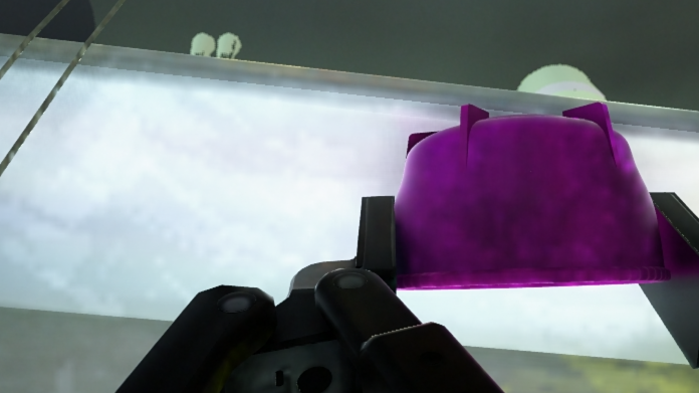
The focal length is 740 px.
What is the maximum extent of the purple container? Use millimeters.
50
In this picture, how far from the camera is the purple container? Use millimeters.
131
